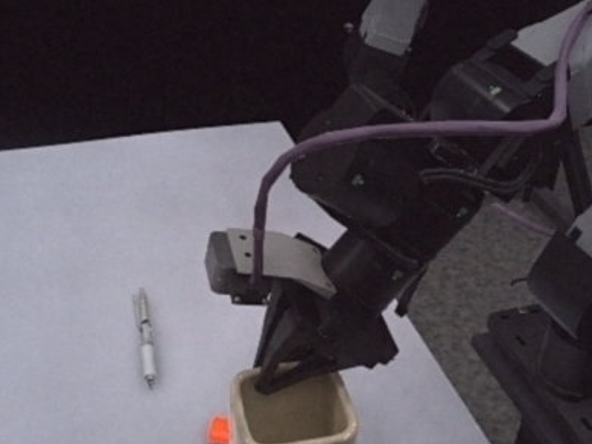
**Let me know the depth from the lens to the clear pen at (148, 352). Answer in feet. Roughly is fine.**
About 3 ft

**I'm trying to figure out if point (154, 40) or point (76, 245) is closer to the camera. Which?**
Point (76, 245)

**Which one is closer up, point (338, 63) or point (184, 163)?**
Point (184, 163)

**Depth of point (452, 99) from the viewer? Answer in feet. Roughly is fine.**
About 2 ft

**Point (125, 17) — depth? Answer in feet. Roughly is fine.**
About 6 ft

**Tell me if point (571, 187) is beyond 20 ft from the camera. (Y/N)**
N

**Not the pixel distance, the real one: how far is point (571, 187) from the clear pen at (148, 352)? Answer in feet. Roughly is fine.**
About 5 ft

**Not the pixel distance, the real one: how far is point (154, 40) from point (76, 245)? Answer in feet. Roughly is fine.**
About 4 ft

